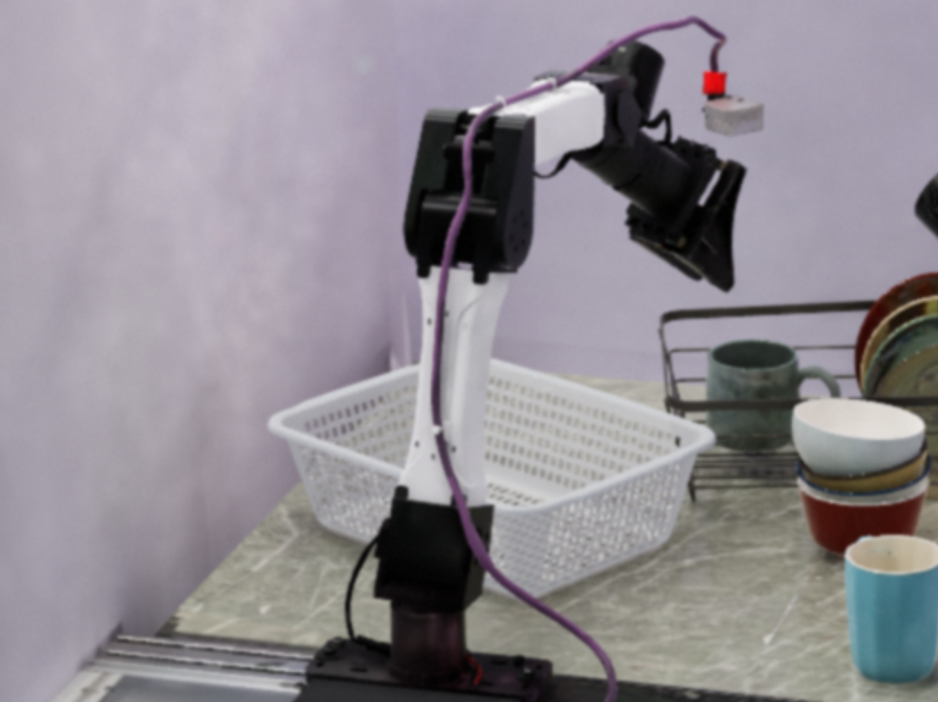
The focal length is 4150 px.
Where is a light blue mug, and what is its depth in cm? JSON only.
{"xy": [901, 592], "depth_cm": 340.9}
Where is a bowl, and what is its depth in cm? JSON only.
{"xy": [835, 442], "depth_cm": 363.7}
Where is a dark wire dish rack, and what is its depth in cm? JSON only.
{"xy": [674, 403], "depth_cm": 377.1}
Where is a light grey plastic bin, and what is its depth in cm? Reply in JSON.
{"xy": [532, 533], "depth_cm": 357.7}
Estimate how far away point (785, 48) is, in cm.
403.1
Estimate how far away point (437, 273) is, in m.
3.406
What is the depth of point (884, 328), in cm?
391.9
